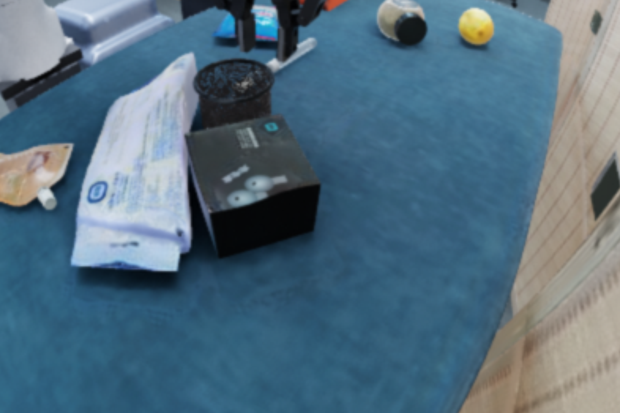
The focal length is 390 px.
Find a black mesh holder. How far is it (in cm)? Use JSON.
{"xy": [215, 122], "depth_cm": 42.6}
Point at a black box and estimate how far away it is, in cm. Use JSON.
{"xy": [232, 172], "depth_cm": 34.2}
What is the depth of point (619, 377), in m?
0.195
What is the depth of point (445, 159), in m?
0.457
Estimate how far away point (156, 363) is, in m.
0.278
